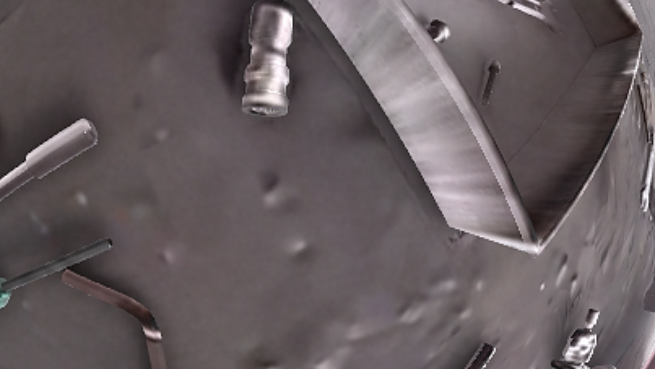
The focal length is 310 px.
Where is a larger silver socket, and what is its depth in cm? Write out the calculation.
Position in the image: (272, 52)
Edges: (250, 55), (285, 57)
Apparent span = sqrt((285 - 250)**2 + (57 - 55)**2) = 35 px
Real span ~ 1.3 cm
Distance = focal length * real span / apparent span = 310 * 1.3 / 35 = 11.5 cm
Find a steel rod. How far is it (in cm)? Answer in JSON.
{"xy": [36, 163], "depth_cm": 9.3}
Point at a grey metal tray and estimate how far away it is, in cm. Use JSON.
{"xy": [490, 164], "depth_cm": 7.7}
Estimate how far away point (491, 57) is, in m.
0.140
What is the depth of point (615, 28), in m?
0.140
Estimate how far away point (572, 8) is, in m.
0.168
